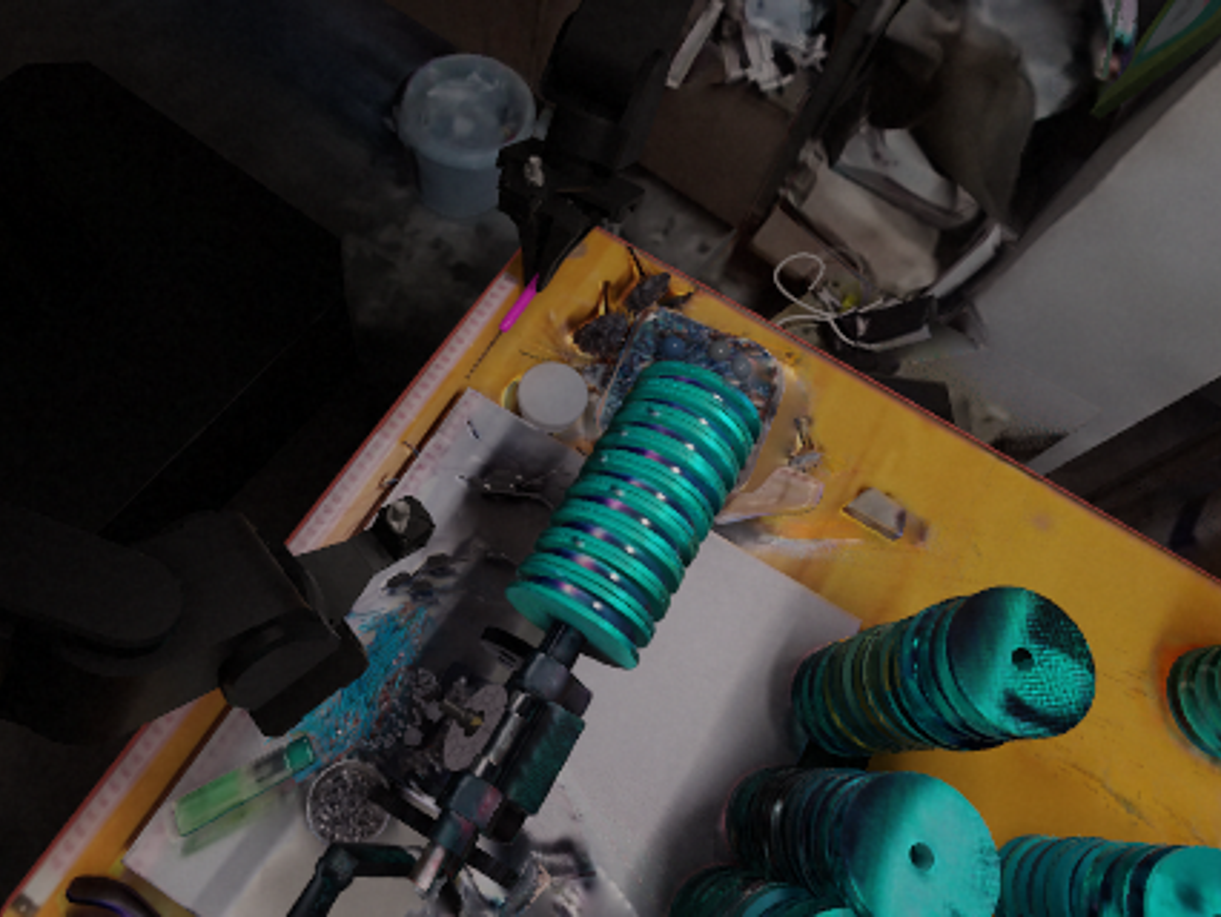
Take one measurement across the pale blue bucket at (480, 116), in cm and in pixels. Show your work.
Real span ~ 25.3 cm
Edges: (421, 197), (491, 57)
Span in the image = sqrt((491 - 421)**2 + (197 - 57)**2) = 157 px
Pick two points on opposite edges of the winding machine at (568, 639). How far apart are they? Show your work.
Real span ~ 28.4 cm
Edges: (410, 880), (734, 387)
Span in the image = sqrt((734 - 410)**2 + (880 - 387)**2) = 590 px
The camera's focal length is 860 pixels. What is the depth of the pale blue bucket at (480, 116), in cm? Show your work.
Distance = focal length * real span / span in the image = 860 * 25.3 / 157 = 138.6 cm
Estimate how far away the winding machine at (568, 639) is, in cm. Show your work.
Distance = focal length * real span / span in the image = 860 * 28.4 / 590 = 41.4 cm
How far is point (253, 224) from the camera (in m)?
1.180
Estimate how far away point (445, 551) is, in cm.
60.8
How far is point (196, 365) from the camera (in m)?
1.094
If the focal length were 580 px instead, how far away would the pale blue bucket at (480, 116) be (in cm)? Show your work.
Distance = focal length * real span / span in the image = 580 * 25.3 / 157 = 93.5 cm
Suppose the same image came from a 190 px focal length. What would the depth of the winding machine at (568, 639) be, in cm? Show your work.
Distance = focal length * real span / span in the image = 190 * 28.4 / 590 = 9.1 cm
